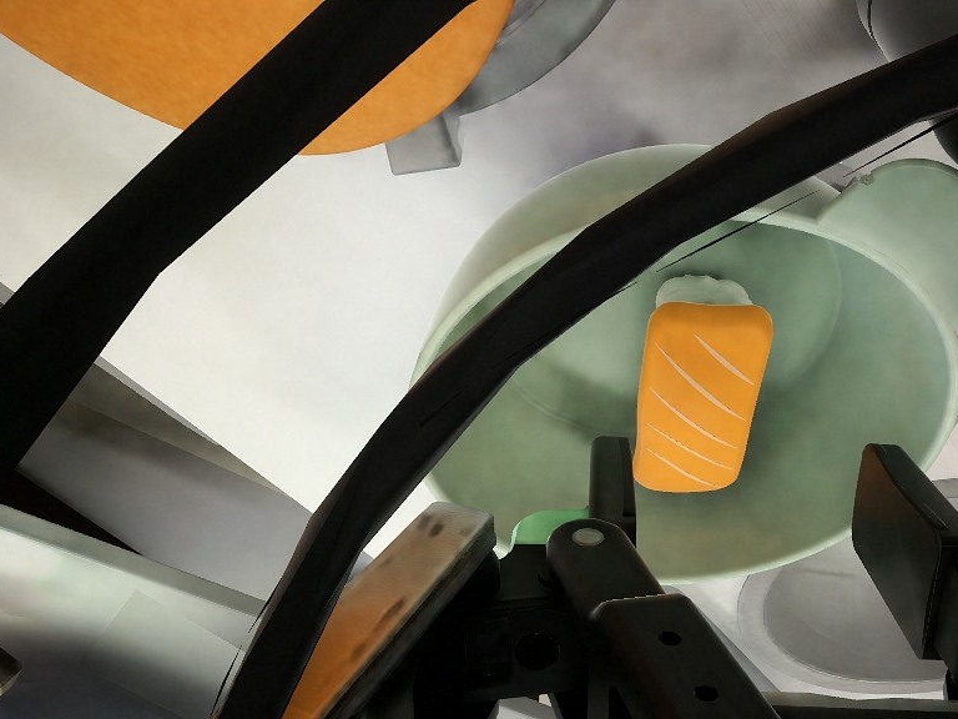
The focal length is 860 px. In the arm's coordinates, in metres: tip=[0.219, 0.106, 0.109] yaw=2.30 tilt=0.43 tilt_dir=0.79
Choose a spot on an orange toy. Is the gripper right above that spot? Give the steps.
Orange toy: pixel (685, 346)
Where the gripper would land: (716, 364)
Offset right in the image ≈ -0.007 m
Offset up in the image ≈ 0.004 m
Image right, in the arm's axes = (cos(yaw), sin(yaw)) = (cos(2.30), sin(2.30)) = (-0.666, 0.746)
Image up, in the arm's axes = (-sin(yaw), cos(yaw)) = (-0.746, -0.666)
Move = offset right × image right + offset up × image up = -0.007 × (-0.666, 0.746) + 0.004 × (-0.746, -0.666) = (0.002, -0.008) m
New position = tip + move = (0.219, 0.106) + (0.002, -0.008) = (0.221, 0.098) m
Distance to move = √(0.002² + (-0.008)²) = 0.008 m
Lined up (within 0.02 m)? 0.008 < 0.02, so yes
